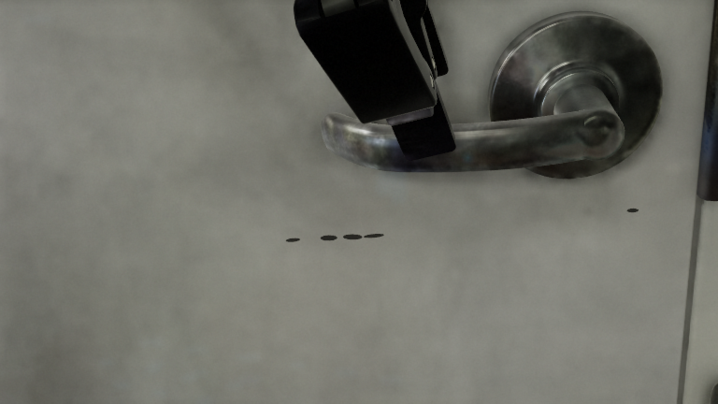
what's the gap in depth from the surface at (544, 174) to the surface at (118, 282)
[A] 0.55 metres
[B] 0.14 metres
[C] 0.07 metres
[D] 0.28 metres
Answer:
C
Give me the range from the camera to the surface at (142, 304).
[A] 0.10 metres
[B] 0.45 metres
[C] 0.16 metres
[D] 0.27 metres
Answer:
B
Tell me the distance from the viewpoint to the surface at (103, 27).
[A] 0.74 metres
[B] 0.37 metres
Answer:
B
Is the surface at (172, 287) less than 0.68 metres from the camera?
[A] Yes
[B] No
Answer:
A
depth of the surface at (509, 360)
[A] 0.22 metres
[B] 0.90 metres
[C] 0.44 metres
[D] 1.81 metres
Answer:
C
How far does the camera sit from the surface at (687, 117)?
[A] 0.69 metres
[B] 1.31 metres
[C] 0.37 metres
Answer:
C
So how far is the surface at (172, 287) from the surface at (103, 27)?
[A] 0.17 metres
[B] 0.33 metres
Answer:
A
